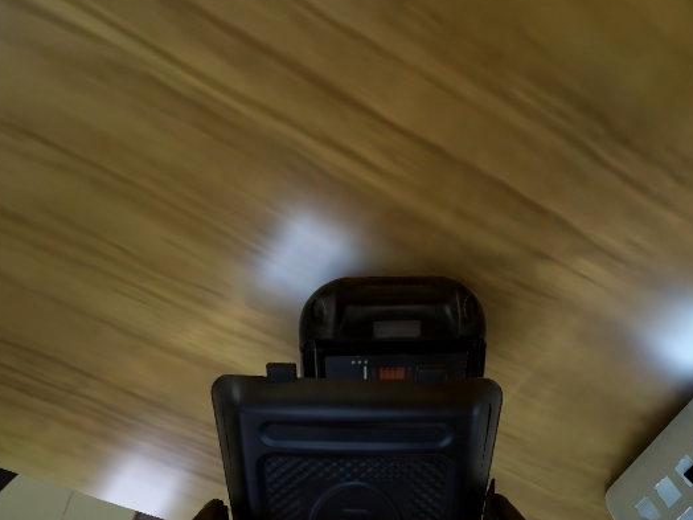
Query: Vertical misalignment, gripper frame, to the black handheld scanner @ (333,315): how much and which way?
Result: up by 3.2 centimetres
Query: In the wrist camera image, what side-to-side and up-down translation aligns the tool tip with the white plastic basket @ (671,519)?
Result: right by 12.5 centimetres, down by 5.8 centimetres
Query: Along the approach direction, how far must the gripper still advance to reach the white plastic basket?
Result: roughly 4.1 centimetres
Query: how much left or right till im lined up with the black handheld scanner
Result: left by 0.9 centimetres
